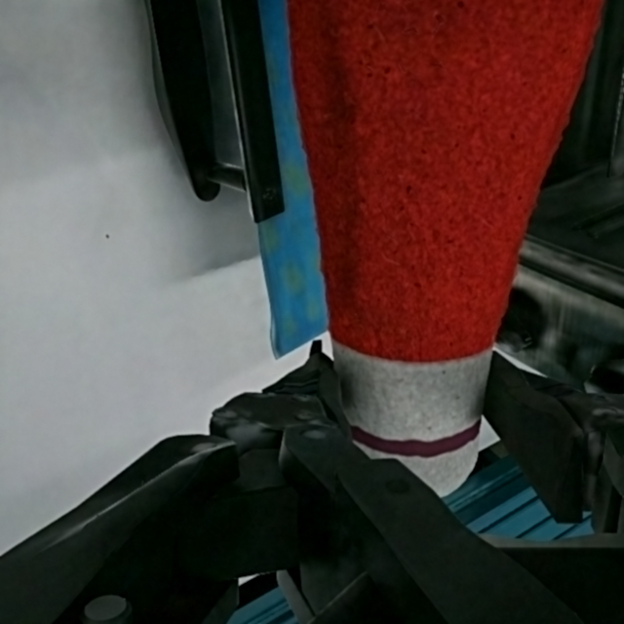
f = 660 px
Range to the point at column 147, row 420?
Approx. 36.4 cm.
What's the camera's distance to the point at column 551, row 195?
Approx. 39.8 cm.
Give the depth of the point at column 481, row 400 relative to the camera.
Approx. 17.4 cm.
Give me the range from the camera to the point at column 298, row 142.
Approx. 26.2 cm.
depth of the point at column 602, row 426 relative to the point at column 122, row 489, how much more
Approx. 3.9 cm.
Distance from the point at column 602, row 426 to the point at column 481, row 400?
Approx. 4.7 cm.
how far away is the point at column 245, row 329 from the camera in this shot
Approx. 36.9 cm.
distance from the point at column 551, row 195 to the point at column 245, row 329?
Approx. 20.1 cm.
